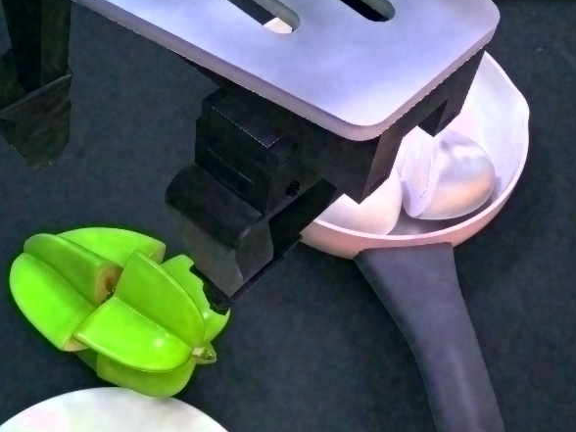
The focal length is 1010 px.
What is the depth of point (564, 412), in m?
0.364
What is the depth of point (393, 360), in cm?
36.3
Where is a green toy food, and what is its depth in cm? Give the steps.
Position in the image: (158, 336)
Edges: (113, 294), (206, 363)
Span in the image = sqrt((206 - 113)**2 + (363 - 294)**2) = 116 px
True span ~ 3.7 cm
Distance from the camera = focal length * true span / span in the image = 1010 * 3.7 / 116 = 32.2 cm
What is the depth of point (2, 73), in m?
0.252
